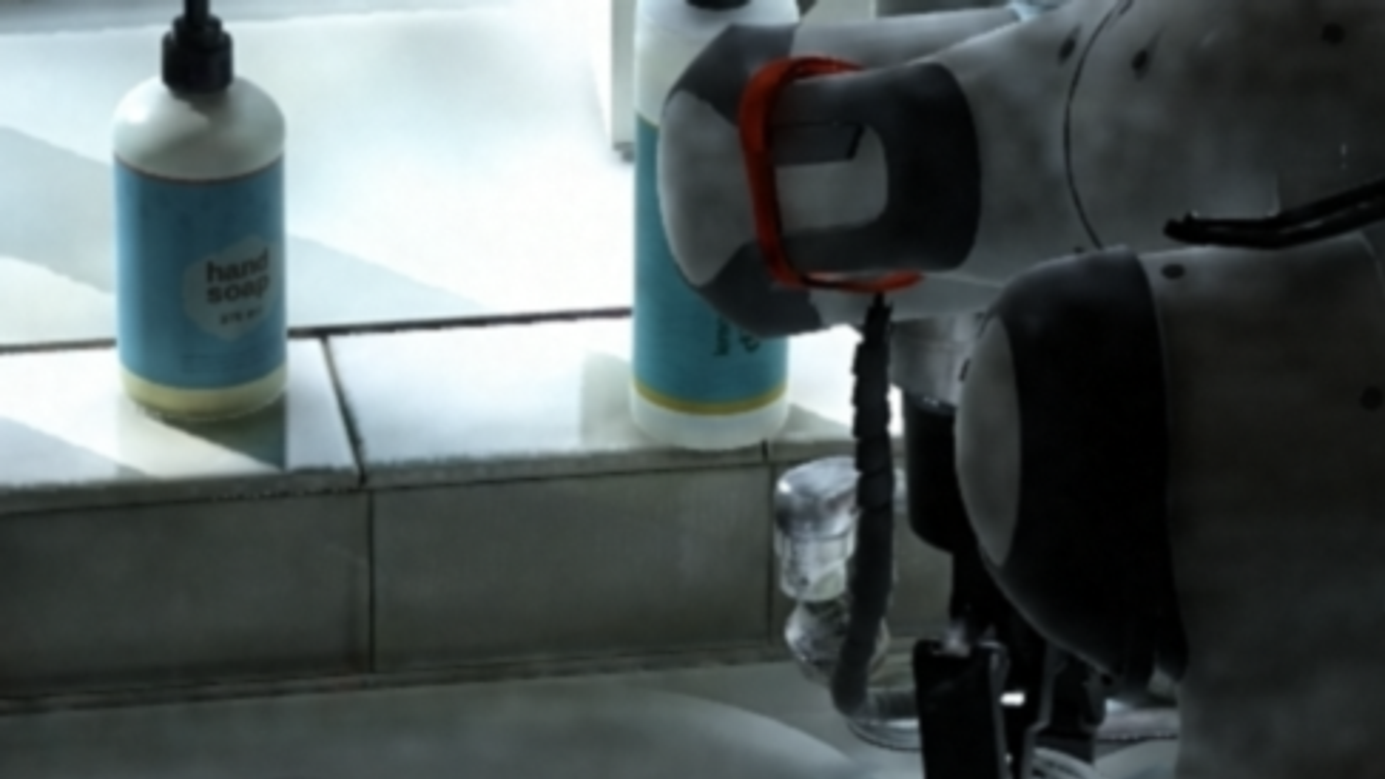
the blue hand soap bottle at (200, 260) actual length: 0.13 metres
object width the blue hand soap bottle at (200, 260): 0.07 metres
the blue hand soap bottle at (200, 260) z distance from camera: 3.10 metres
